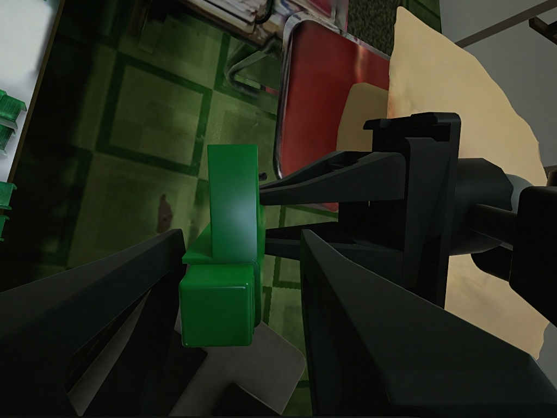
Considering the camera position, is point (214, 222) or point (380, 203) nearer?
point (214, 222)

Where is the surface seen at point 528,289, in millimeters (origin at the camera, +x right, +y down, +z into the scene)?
(88, 28, 120)

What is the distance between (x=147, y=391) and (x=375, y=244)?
0.390ft

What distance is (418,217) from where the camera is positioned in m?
0.160

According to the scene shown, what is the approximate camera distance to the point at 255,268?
84mm

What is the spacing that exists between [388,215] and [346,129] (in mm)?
571

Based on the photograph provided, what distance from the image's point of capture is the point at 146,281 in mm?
82

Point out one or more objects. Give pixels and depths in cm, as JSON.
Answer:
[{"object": "green plastic block", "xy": [234, 289], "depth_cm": 7.3}]

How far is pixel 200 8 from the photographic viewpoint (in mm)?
807

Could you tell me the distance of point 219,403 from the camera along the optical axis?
78.9cm

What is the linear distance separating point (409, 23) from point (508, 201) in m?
0.540

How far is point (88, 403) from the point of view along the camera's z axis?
2.182ft

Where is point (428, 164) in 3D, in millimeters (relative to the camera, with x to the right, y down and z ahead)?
(68, -20, 153)

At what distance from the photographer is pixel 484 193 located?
175 millimetres

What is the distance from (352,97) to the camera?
0.745m

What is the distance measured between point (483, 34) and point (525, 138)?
1.848 feet

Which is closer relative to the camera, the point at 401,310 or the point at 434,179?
the point at 401,310

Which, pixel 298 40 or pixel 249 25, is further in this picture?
pixel 249 25
